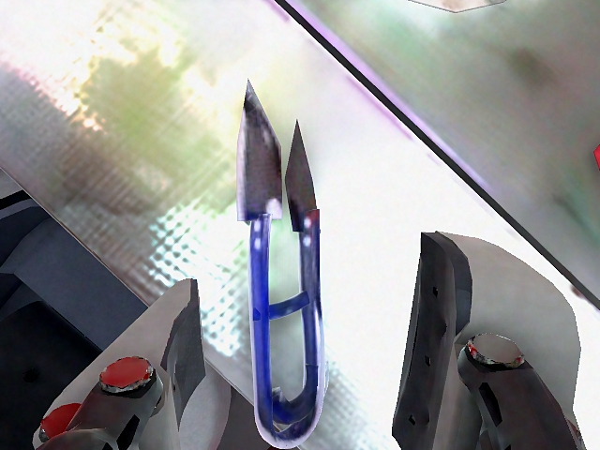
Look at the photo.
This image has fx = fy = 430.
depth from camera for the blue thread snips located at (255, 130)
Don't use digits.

One hundred fifty-seven millimetres.

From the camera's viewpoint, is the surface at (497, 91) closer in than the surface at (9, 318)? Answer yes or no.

Yes.

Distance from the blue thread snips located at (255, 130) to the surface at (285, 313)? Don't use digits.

Sixty-seven millimetres.

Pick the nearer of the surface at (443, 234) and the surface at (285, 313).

The surface at (443, 234).

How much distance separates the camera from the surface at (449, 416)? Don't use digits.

Seventy-one millimetres.

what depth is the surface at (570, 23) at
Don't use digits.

One hundred seventy millimetres.

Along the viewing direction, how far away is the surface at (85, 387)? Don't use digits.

Seventy-seven millimetres.

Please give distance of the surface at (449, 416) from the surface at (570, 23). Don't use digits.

One hundred seventy millimetres.

